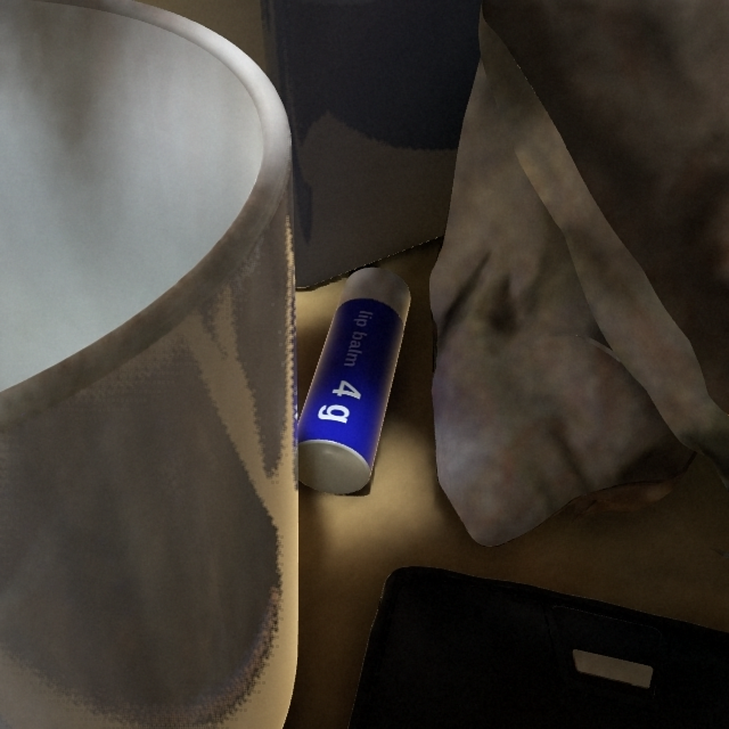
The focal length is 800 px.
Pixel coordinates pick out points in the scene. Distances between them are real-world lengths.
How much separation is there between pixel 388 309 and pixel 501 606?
3.78 inches

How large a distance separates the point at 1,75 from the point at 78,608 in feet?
0.268

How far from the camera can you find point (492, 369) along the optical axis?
7.21 inches

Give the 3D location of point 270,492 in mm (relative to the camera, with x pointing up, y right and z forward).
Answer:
(-15, -11, 94)

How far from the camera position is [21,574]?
0.064 meters

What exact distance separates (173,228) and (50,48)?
0.030m

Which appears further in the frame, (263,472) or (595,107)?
(595,107)

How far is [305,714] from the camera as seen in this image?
0.161m

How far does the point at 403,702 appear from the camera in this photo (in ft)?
0.443

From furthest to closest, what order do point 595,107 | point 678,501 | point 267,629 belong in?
point 678,501
point 595,107
point 267,629

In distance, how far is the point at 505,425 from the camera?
17.6 centimetres

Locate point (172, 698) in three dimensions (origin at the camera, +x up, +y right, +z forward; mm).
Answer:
(-39, -23, 94)

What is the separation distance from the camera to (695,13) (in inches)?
5.59

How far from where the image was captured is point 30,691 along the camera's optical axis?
0.075 meters

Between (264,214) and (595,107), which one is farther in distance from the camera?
(595,107)

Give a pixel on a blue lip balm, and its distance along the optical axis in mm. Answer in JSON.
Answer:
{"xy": [338, 388], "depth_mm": 196}

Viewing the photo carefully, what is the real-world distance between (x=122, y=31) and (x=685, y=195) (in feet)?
0.298

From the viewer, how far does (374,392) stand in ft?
0.654
